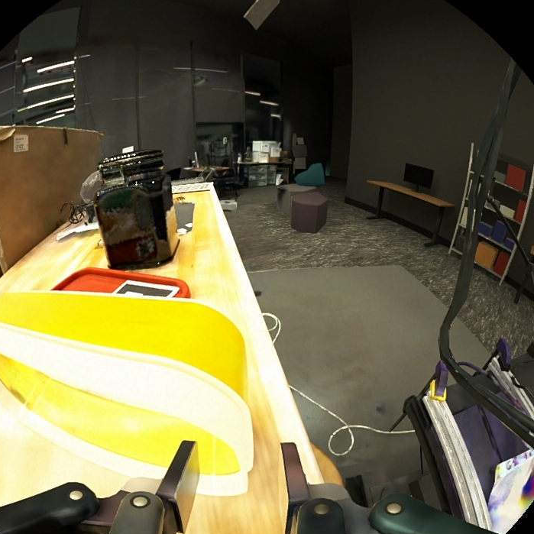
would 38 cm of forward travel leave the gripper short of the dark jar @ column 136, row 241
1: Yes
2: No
2
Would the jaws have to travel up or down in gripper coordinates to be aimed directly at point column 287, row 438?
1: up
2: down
2
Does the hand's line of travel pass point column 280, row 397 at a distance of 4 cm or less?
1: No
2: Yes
2
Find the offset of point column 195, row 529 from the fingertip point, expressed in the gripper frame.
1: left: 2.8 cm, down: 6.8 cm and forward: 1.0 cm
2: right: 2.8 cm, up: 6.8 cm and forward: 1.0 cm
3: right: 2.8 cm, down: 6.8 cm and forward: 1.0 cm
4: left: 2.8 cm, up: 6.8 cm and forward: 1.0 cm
1
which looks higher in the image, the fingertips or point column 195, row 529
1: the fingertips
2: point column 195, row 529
1
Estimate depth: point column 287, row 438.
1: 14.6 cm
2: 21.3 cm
1
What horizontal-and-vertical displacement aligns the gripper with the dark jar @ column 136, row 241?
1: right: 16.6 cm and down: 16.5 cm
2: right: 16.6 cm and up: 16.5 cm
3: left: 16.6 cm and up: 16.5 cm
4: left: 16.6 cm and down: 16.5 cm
3
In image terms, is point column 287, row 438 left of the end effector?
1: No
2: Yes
1
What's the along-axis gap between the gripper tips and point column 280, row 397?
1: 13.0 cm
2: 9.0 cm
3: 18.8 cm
2
